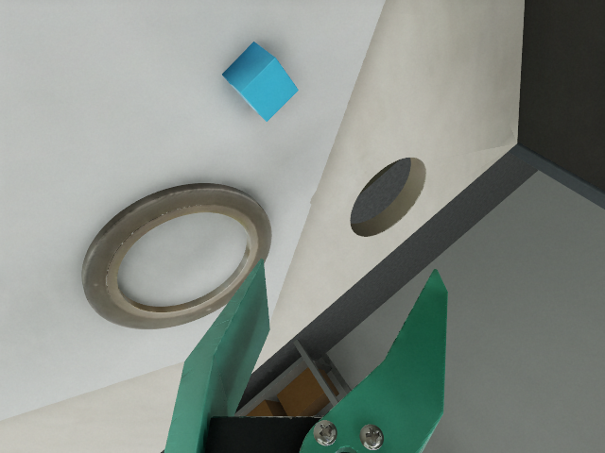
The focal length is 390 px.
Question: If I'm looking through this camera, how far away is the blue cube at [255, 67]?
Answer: 15.8 centimetres

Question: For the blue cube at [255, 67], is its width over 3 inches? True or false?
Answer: false

